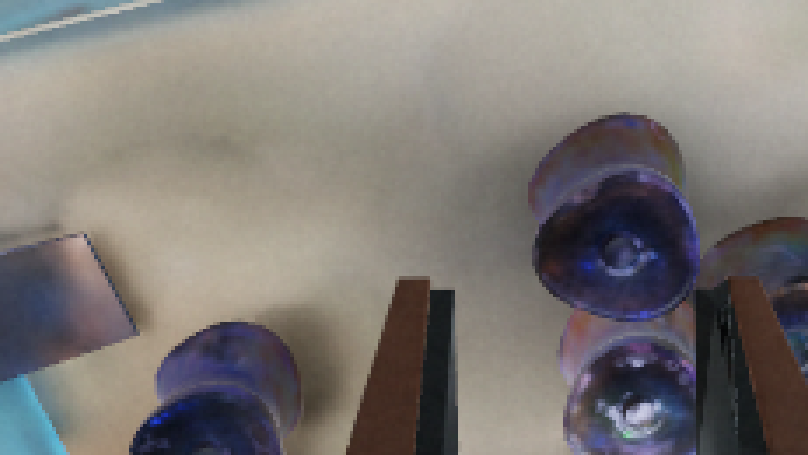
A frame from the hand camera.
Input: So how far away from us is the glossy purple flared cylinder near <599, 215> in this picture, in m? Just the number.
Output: 0.190
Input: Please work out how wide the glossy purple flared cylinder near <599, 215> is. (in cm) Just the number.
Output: 2.1
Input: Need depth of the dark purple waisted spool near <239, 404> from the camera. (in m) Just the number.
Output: 0.206
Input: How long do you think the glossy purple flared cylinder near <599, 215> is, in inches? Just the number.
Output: 1.2
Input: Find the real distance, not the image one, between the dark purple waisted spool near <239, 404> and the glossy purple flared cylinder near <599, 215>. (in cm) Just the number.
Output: 6.0
